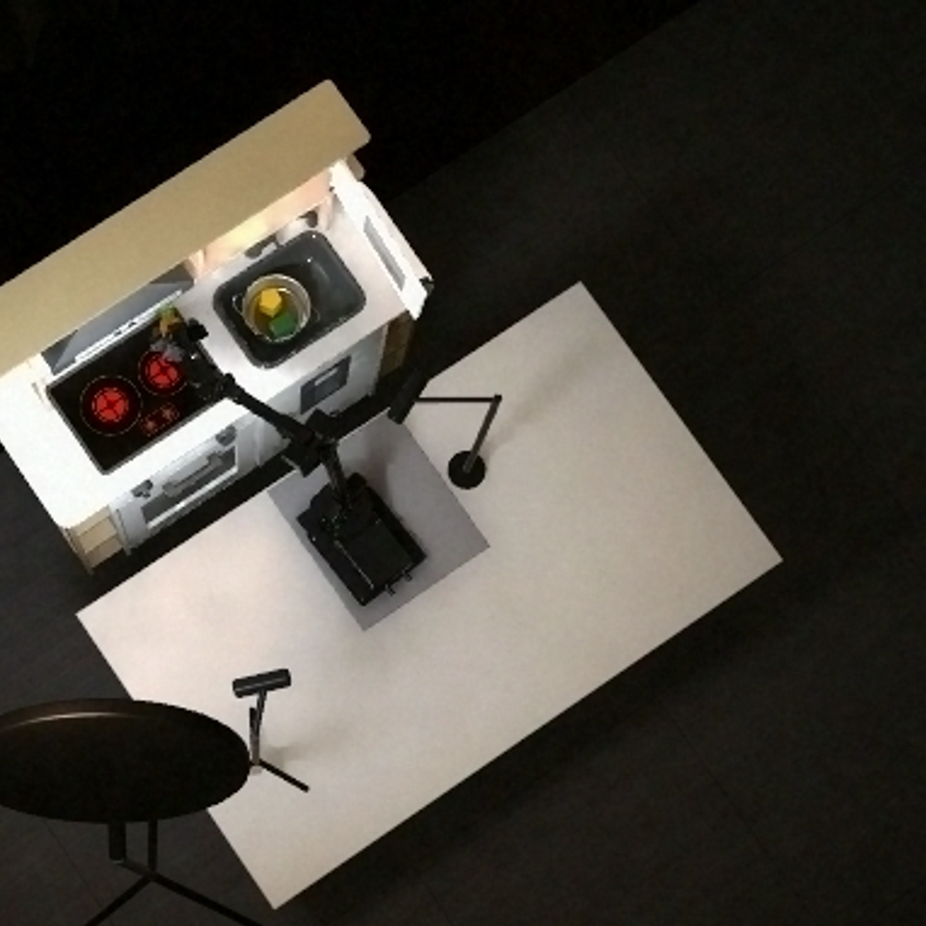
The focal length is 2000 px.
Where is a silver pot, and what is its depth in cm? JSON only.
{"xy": [294, 301], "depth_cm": 363.2}
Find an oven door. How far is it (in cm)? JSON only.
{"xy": [209, 483], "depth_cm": 396.4}
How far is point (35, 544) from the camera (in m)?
4.06
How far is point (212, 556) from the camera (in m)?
3.62
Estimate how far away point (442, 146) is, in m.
4.20
